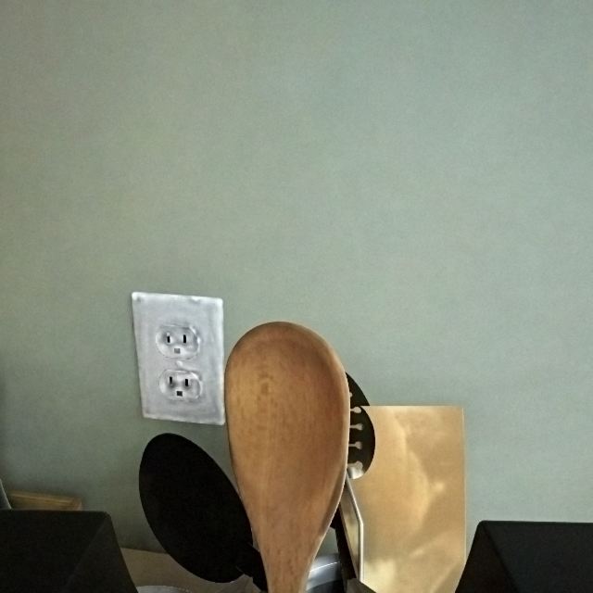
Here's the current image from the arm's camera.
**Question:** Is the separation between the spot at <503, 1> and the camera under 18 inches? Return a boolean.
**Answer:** True

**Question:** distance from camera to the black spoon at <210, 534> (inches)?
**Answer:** 11.0 inches

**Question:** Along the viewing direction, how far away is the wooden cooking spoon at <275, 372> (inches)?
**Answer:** 8.8 inches

